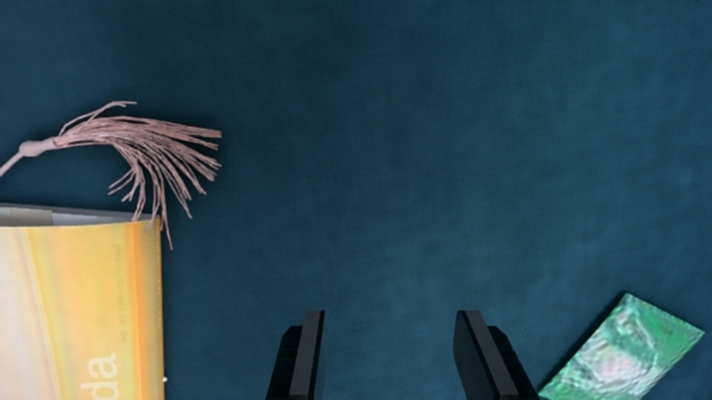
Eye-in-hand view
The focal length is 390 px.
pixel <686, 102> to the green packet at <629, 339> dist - 15.9 cm
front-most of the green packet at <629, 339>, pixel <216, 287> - pixel <216, 287>
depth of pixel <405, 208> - 21.1 cm
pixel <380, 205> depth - 20.7 cm
